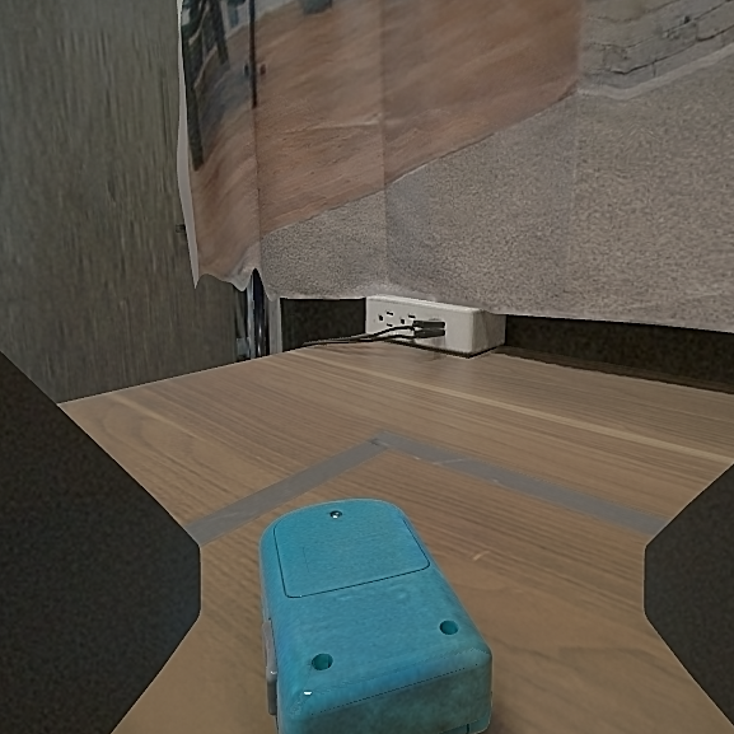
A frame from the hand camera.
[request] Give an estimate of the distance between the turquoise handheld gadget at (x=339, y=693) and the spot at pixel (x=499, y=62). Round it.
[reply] roughly 48 cm
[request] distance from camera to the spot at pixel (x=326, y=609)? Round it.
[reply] roughly 14 cm
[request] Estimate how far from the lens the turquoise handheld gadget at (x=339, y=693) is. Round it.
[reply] roughly 12 cm
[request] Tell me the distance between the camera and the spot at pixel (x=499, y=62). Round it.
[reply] roughly 44 cm
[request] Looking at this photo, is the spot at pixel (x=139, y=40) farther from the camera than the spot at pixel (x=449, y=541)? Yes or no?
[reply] yes
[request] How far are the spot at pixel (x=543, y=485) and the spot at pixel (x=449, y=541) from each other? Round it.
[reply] roughly 7 cm
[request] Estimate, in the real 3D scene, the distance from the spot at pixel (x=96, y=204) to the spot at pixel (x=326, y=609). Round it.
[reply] roughly 157 cm
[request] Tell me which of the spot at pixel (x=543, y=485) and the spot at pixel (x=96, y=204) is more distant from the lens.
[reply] the spot at pixel (x=96, y=204)
